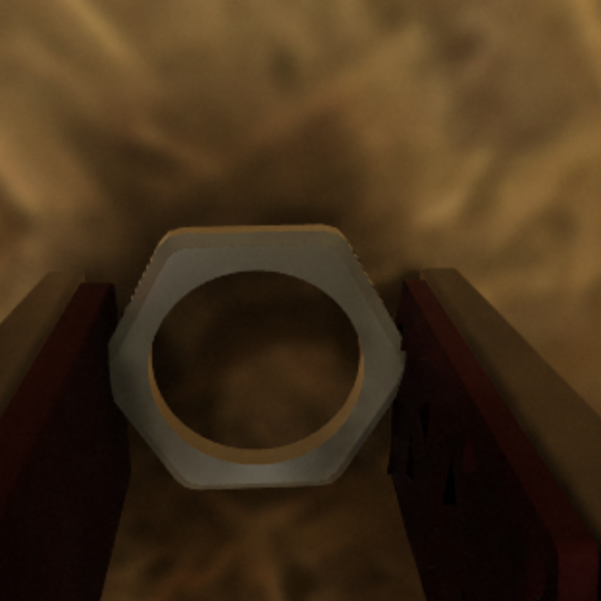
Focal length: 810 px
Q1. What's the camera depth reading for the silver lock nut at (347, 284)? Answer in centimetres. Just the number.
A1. 7.0

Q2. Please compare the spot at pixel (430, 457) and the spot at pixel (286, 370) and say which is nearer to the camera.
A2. spot at pixel (430, 457)

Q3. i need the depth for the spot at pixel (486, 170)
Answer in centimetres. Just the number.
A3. 8.8

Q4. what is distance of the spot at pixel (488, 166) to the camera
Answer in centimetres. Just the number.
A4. 8.8

